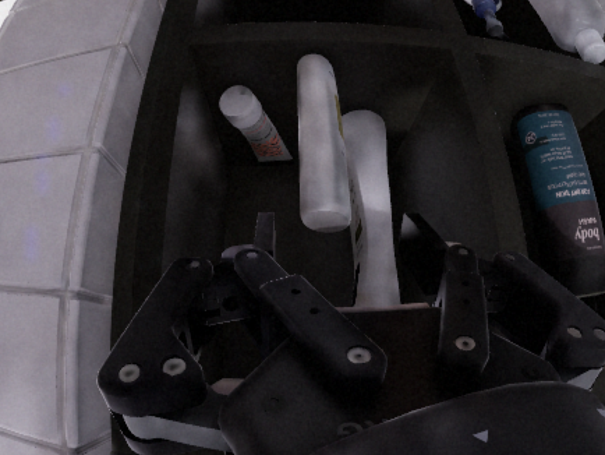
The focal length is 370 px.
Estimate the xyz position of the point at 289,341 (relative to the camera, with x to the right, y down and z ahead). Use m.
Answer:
(-0.003, 0.028, 0.088)

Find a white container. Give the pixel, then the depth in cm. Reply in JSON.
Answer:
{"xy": [326, 172], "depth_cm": 21.3}

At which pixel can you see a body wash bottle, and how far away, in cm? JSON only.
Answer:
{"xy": [547, 144], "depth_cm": 27.3}

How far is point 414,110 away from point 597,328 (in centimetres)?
26.6

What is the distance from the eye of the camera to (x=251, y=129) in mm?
288

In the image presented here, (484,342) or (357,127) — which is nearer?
(484,342)

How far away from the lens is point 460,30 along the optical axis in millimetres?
241

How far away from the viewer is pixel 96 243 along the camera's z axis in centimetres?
16.7

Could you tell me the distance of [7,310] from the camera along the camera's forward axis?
0.141 m

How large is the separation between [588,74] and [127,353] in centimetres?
37.4

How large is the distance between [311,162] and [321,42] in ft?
0.293

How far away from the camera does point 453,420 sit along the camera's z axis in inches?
1.50

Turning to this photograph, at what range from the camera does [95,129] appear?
0.171m

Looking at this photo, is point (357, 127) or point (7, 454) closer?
point (7, 454)

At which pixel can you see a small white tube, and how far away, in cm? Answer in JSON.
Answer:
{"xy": [268, 147], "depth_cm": 33.2}

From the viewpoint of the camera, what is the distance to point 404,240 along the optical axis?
0.166 metres

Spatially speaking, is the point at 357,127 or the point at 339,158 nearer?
the point at 339,158

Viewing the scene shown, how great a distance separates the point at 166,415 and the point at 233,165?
0.358 m

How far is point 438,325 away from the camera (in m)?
0.093

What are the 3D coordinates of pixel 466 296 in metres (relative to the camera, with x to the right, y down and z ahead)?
(0.045, 0.019, 0.094)
